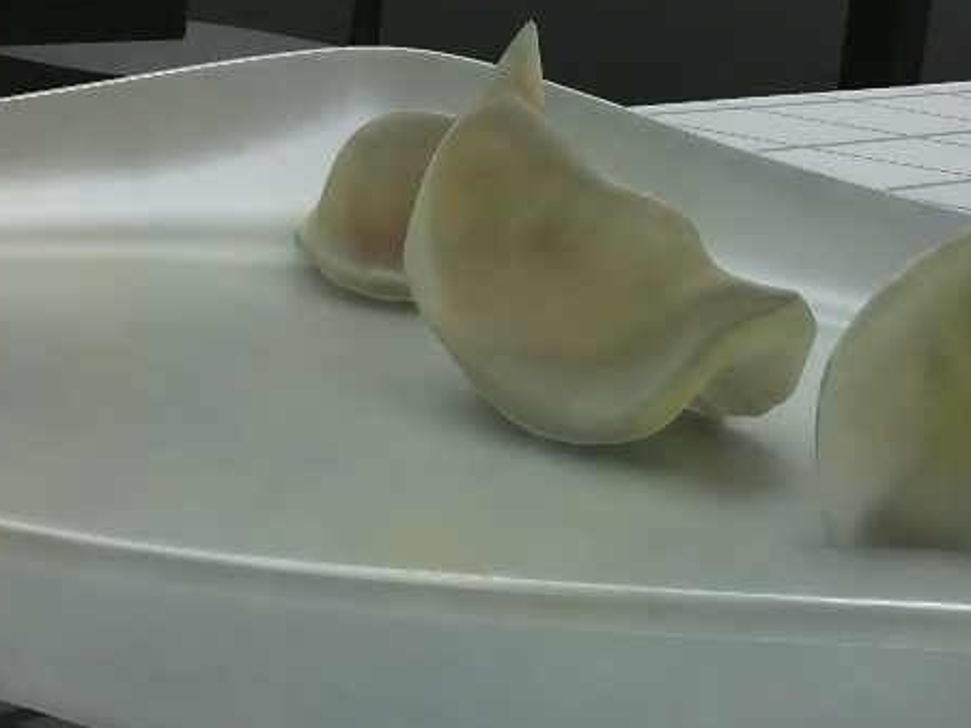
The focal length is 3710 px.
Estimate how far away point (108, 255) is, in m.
0.446
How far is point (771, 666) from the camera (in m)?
0.225
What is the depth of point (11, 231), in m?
0.444
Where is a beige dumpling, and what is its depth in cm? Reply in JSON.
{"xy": [649, 328], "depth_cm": 35.9}
